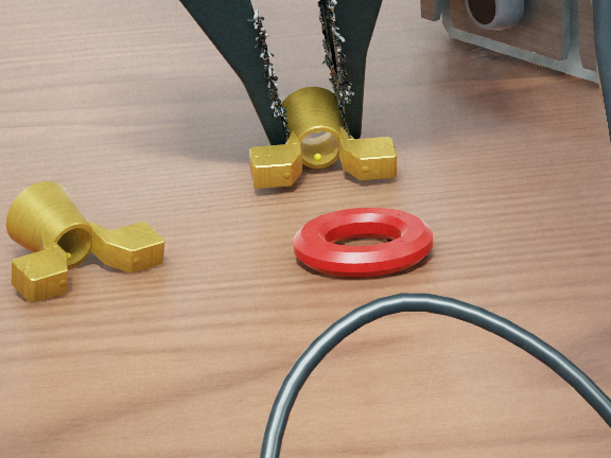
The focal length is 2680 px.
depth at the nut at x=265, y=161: 30.4 inches
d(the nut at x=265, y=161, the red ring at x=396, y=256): 3.0 inches
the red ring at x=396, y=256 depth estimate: 28.0 inches
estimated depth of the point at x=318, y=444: 24.4 inches
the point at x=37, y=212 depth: 28.6 inches
